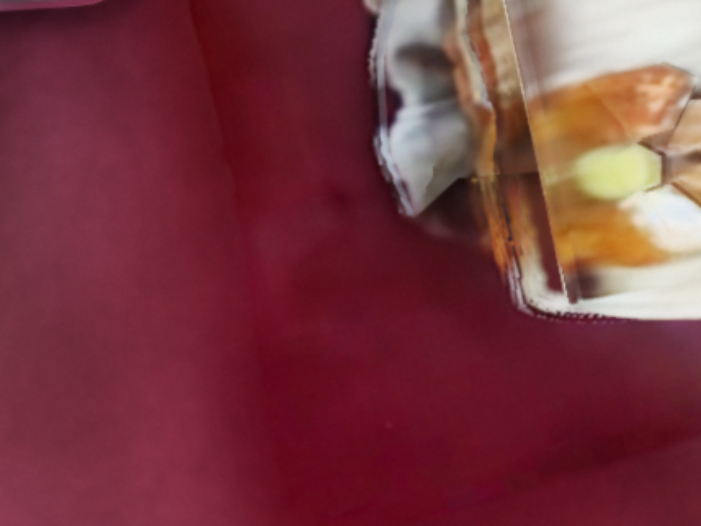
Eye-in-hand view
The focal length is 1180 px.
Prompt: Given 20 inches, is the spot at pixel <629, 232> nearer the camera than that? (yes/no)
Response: Yes.

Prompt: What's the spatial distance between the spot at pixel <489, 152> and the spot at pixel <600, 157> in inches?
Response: 2.5 inches.

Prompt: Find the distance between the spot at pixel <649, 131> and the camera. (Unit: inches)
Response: 10.9 inches.

